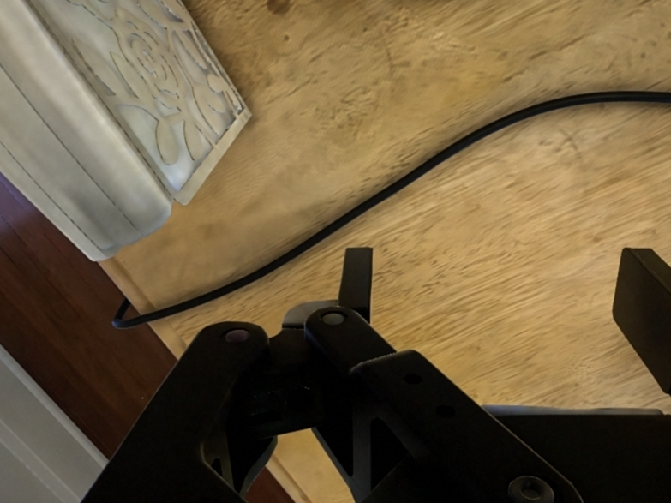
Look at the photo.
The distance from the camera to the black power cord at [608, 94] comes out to 35.1 centimetres.
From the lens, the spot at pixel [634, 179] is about 38.8 centimetres away.
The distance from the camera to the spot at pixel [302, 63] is 36.6 centimetres.
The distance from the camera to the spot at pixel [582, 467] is 8.5 centimetres.
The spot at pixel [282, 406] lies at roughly 11.9 centimetres from the camera.
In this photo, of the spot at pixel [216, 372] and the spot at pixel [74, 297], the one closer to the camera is the spot at pixel [216, 372].
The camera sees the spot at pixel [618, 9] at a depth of 34.5 centimetres.
